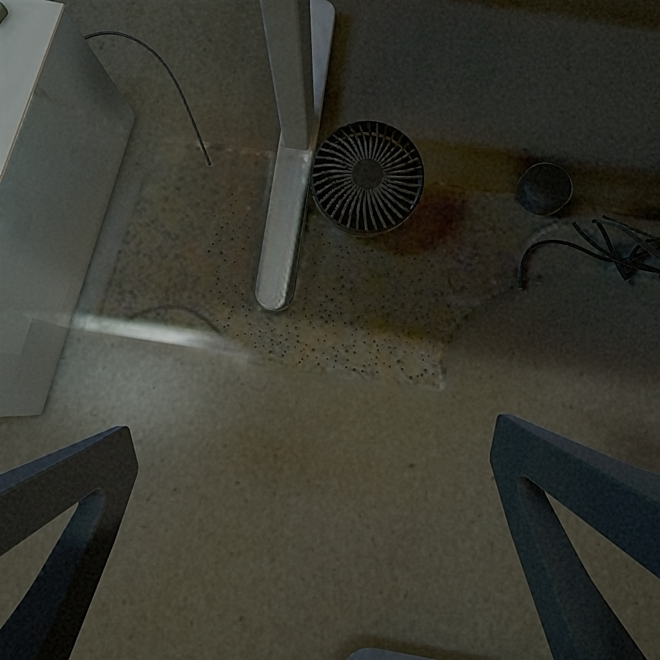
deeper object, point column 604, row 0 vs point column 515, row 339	point column 604, row 0
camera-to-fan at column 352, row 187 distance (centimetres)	74.8
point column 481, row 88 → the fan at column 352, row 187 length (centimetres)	39.6
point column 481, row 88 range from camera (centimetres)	87.9
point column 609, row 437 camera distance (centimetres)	76.2
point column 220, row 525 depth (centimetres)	73.1
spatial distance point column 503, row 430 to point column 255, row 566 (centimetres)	75.0
